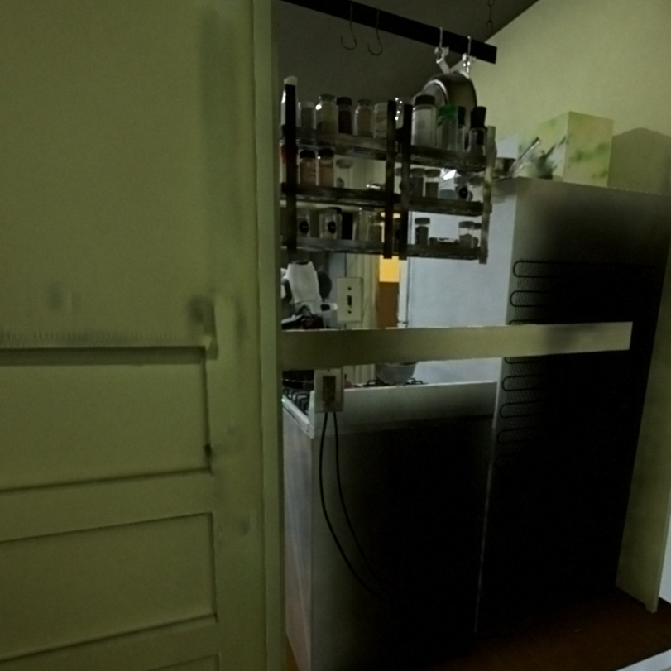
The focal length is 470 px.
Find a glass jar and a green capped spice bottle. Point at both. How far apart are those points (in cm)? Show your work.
Glass jar: at (328, 109), depth ~ 117.4 cm
Green capped spice bottle: at (449, 122), depth ~ 127.4 cm
Difference in the image plane ~ 32.4 cm
Depth difference = 127.4 - 117.4 = 10.0 cm
Distance = sqrt(difference in the image plane**2 + depth difference**2) = sqrt(32.4**2 + 10.0**2) = 33.9 cm
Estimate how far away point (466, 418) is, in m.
1.490
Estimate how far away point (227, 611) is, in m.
1.123
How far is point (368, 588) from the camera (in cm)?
145.7
